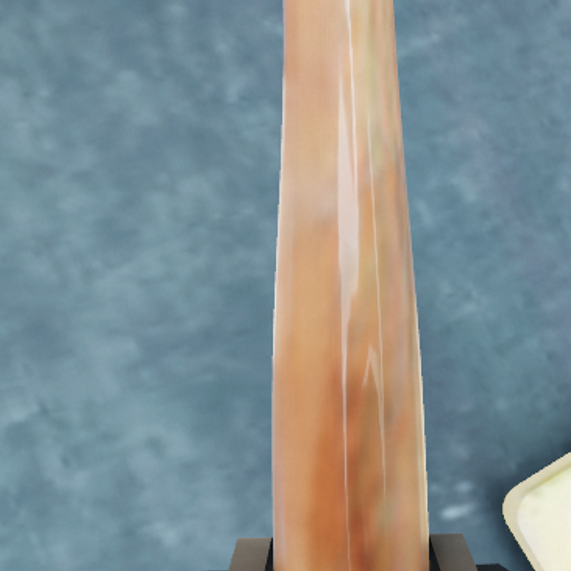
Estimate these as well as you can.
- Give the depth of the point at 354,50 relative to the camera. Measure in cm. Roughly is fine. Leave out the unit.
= 13
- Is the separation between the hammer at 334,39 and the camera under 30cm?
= Yes.
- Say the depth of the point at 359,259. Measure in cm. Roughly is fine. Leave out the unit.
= 13
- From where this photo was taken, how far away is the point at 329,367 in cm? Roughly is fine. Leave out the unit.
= 13
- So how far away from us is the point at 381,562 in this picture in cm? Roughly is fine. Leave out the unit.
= 13
